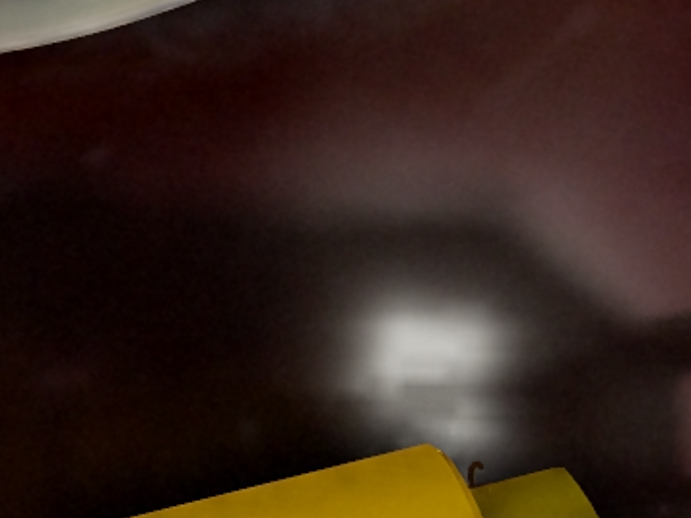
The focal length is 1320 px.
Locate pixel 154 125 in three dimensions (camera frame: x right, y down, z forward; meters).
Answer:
(-0.014, -0.010, 0.099)

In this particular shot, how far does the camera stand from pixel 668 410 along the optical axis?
110 millimetres

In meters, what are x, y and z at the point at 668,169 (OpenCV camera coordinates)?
(0.026, -0.007, 0.107)

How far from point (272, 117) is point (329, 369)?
2.0 centimetres

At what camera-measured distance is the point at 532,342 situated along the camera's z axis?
0.107m

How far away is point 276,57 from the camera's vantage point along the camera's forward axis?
100 millimetres

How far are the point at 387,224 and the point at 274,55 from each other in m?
0.016

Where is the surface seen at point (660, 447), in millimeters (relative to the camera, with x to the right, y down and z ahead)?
(26, 16, 111)

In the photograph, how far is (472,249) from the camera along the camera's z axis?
105mm

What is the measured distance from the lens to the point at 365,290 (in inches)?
4.10

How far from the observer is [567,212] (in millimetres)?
106

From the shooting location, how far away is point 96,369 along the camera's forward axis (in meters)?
0.101

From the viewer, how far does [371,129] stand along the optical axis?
0.335ft

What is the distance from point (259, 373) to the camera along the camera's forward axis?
0.340 ft

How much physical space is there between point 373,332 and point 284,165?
0.049 feet

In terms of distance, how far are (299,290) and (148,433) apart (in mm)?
16

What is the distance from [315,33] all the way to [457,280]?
23 mm
